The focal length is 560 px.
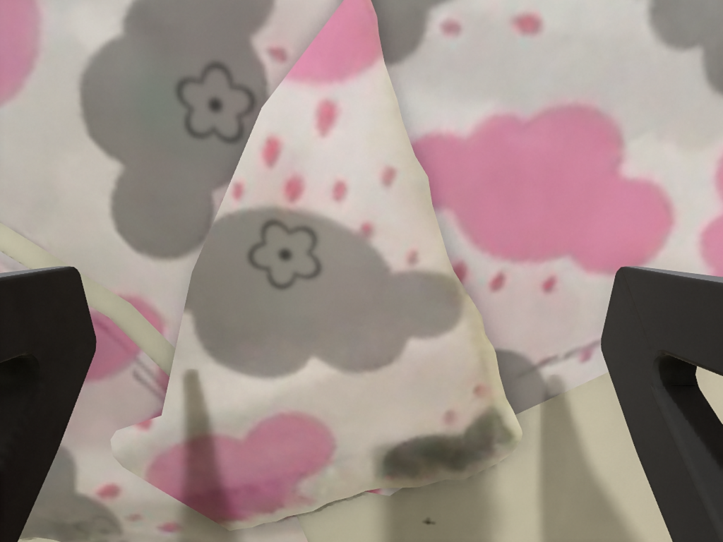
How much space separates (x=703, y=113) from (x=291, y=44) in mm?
80

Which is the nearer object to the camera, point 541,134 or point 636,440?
point 636,440

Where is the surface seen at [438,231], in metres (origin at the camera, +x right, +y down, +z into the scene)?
(0.016, -0.008, 0.116)

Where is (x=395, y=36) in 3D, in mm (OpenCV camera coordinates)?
(6, -44, 105)

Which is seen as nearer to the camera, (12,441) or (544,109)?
(12,441)

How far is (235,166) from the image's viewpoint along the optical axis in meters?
0.11

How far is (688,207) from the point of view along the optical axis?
0.12 m

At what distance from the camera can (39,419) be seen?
0.07 meters

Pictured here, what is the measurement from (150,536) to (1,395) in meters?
0.10

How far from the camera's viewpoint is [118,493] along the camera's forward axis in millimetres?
142

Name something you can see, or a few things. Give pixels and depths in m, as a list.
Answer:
- small cloud fabric offcut (270, 349): 0.124 m

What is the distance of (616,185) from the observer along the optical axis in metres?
0.11

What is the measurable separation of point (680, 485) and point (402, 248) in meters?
0.07

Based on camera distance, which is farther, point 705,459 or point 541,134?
point 541,134

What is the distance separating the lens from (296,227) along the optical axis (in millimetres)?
114

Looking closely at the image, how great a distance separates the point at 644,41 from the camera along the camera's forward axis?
10.4 cm

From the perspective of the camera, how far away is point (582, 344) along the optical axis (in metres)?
0.13

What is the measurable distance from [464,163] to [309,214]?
33mm
